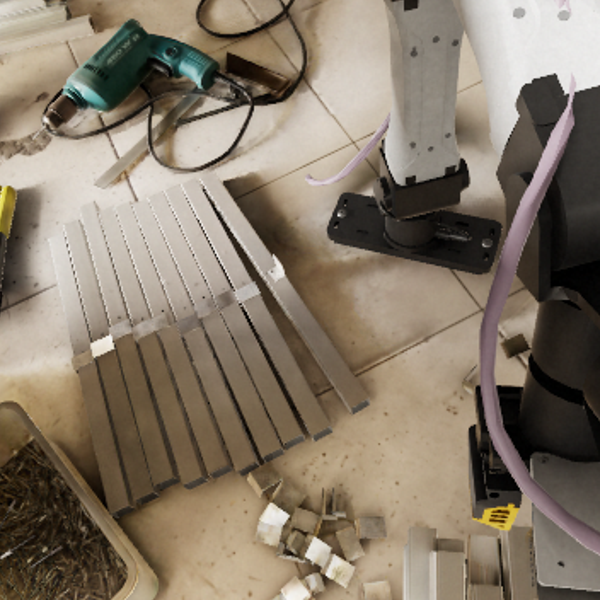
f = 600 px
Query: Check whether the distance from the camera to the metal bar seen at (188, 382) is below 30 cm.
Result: nope
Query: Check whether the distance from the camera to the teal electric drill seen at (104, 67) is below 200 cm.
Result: yep
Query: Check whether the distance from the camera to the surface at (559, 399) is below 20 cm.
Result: nope
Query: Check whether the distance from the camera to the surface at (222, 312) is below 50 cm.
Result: nope
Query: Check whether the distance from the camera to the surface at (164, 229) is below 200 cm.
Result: yep
